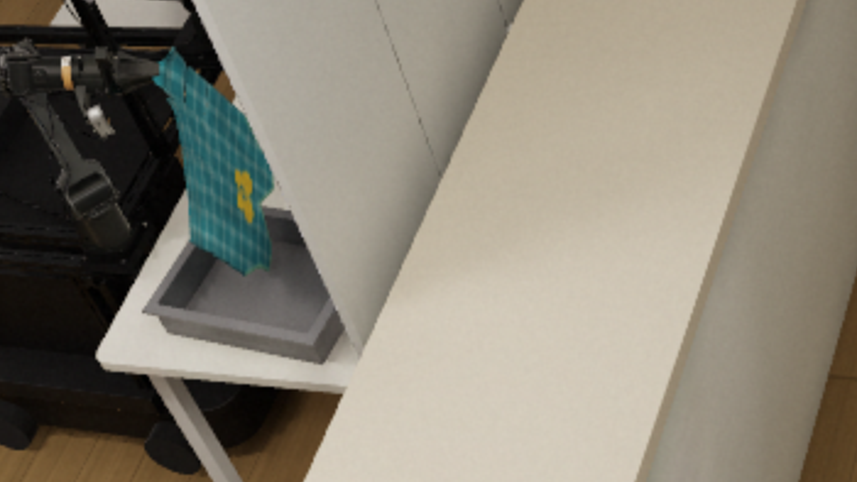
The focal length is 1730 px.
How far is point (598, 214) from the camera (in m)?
2.863
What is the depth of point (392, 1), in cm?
289.1
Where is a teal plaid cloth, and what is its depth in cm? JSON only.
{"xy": [236, 155], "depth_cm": 318.6}
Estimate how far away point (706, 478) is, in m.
2.947
